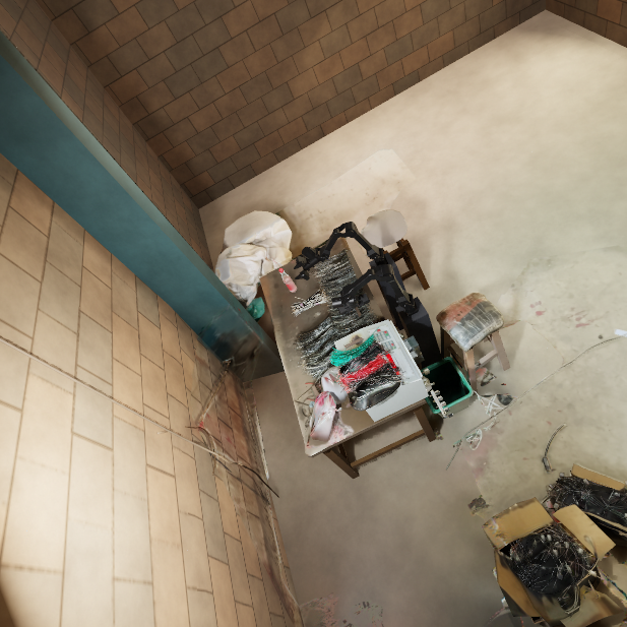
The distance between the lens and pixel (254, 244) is 3.58 m.
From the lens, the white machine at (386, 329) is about 2.26 m away.
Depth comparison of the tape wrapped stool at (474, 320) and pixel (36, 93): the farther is the tape wrapped stool at (474, 320).
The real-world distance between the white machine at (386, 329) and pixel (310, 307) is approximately 0.70 m.
